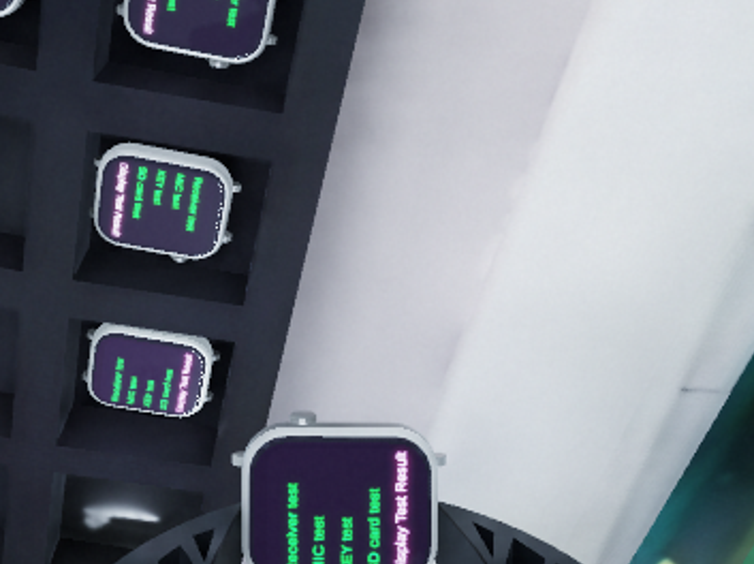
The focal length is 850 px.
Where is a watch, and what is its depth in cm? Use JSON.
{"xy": [334, 500], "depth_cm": 19.1}
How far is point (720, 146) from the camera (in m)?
0.291
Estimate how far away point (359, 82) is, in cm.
28.2
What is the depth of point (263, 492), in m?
0.190
